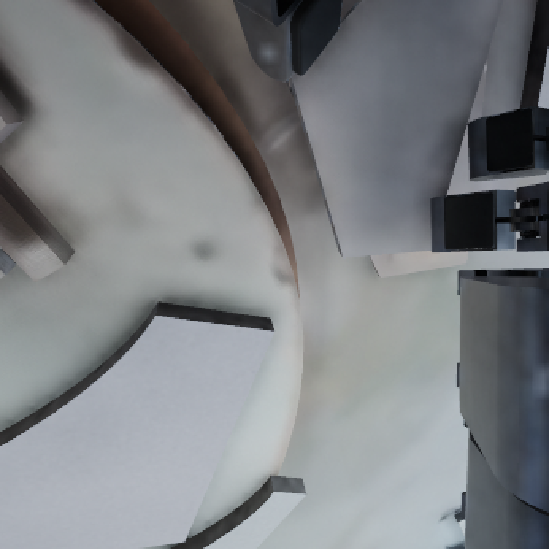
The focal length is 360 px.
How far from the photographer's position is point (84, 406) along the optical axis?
0.151 m

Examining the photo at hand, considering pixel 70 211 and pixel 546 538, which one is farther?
pixel 70 211

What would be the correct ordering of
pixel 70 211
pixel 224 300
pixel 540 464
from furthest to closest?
pixel 224 300 > pixel 70 211 > pixel 540 464

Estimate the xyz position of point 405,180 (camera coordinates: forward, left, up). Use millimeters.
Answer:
(144, -57, 39)

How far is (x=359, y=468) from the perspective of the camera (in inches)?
11.65

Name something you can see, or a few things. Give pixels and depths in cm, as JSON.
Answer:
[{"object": "flat grey offcut", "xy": [395, 42], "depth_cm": 12.2}]

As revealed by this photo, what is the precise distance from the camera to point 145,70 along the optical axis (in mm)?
113

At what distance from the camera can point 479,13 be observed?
0.396ft

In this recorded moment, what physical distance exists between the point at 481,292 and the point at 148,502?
0.630ft

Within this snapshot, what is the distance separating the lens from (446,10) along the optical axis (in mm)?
119

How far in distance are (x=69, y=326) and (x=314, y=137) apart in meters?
0.113

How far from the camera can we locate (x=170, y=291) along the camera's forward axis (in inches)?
5.73

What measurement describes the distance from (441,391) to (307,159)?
0.701ft

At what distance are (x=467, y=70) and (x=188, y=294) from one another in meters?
0.136

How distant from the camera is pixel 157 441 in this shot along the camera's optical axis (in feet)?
0.542

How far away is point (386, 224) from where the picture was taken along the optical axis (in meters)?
0.152

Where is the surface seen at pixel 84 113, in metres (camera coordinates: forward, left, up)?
(0.116, 0.052, 0.046)
